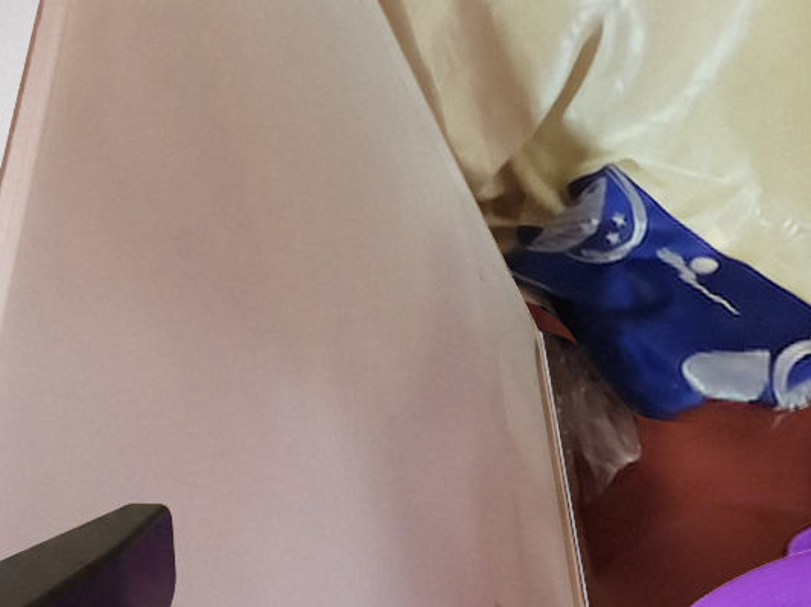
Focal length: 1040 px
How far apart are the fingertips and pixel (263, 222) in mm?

337

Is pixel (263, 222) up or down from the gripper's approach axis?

down

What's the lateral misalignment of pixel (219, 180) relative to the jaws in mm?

left: 113

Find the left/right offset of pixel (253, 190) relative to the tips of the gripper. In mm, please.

left: 107

